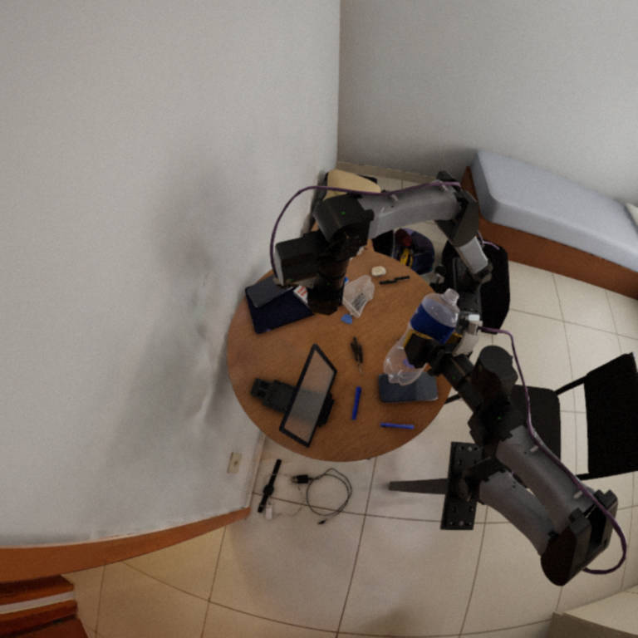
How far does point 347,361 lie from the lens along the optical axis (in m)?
0.768

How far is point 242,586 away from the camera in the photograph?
1.046 metres

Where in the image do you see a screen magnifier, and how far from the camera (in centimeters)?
[310,402], 64.2 centimeters

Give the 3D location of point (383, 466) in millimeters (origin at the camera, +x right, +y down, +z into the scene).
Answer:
(295, 676, 1331)

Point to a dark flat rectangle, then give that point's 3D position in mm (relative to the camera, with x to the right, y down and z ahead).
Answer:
[285,310], at (-88, -23, 831)

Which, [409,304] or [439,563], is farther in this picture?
[439,563]

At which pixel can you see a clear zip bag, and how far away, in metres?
(358, 300), 0.837 metres

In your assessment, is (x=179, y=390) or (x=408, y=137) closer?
(x=179, y=390)

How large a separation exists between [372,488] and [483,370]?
3.588 feet

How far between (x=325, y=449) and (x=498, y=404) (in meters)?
0.382

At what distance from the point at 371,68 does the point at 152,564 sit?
3070 mm

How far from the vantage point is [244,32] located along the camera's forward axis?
49.1cm

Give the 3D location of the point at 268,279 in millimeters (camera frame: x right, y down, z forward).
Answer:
(-140, -110, 871)

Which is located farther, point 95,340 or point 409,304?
point 409,304

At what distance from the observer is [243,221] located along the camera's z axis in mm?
793

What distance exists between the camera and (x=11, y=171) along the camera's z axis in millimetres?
172

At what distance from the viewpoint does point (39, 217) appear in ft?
0.736

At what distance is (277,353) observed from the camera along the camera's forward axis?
0.780 m

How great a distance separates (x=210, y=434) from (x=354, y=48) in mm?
2192

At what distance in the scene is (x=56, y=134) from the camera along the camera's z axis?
0.209 m
